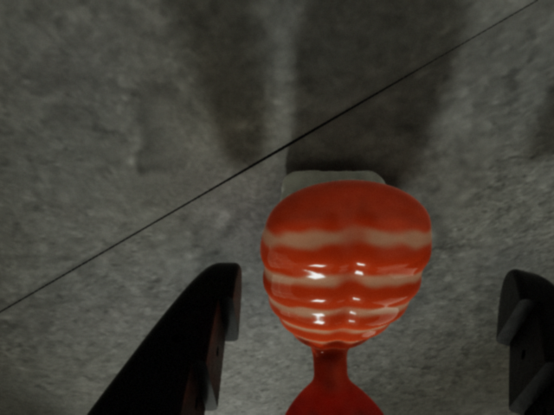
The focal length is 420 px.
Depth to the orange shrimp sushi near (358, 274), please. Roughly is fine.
roughly 2 inches
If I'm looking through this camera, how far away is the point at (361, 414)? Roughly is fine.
roughly 3 inches
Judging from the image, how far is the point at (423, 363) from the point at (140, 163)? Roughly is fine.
roughly 4 inches
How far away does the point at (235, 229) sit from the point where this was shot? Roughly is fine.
roughly 3 inches
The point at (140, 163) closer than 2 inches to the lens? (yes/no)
no
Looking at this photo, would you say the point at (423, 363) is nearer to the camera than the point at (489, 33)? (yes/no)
no
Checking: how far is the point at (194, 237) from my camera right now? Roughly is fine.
roughly 3 inches
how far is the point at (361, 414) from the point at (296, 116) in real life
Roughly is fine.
roughly 2 inches
